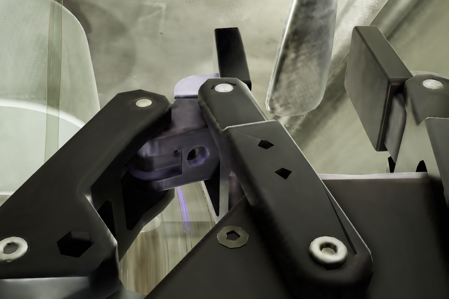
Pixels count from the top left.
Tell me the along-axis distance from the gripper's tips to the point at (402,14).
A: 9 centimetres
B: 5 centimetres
A

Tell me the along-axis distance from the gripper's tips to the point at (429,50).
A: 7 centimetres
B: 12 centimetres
A

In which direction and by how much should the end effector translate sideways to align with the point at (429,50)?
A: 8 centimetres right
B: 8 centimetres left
A

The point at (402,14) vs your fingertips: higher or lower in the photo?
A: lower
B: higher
B

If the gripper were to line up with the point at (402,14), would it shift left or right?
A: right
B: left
A

